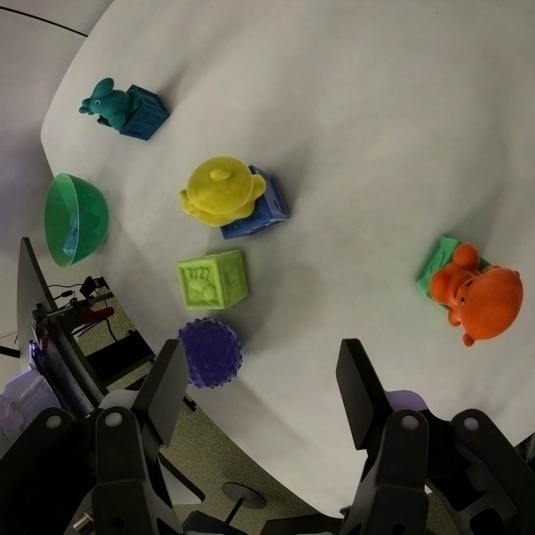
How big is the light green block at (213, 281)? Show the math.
True size ≈ 7.4 cm
Opposite edges: (181, 287), (245, 276)
Size in the image = √((245 - 181)² + (287 - 276)²) = 65 px
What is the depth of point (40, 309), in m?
0.300
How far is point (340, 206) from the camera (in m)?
0.253
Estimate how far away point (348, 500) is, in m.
0.312
